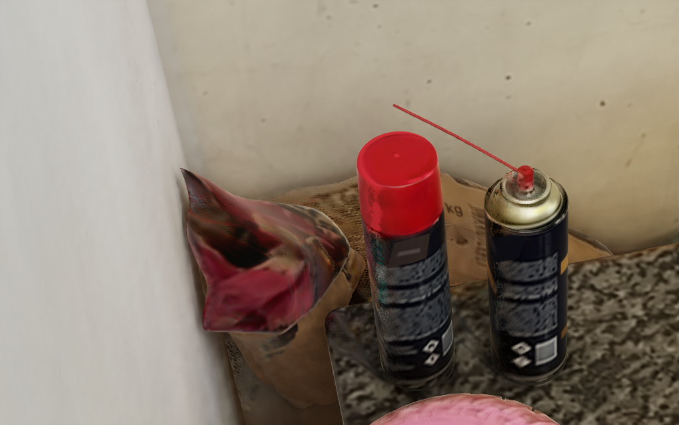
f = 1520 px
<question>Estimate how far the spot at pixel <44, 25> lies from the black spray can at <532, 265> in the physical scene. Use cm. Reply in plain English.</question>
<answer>About 44.6cm, straight-line.</answer>
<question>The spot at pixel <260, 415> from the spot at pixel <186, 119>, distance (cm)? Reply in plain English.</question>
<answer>I'd say 27.8cm.</answer>
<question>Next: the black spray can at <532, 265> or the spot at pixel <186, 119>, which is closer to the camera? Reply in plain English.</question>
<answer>Should be the black spray can at <532, 265>.</answer>
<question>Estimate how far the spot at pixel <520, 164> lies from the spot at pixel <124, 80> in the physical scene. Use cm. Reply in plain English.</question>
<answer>Approximately 56.3cm.</answer>
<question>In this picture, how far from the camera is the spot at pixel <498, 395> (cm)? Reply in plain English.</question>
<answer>106.7cm, roughly.</answer>
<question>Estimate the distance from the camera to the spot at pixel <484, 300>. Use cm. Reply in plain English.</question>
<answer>112.8cm, roughly.</answer>
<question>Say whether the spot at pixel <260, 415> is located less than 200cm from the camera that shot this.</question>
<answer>Yep</answer>
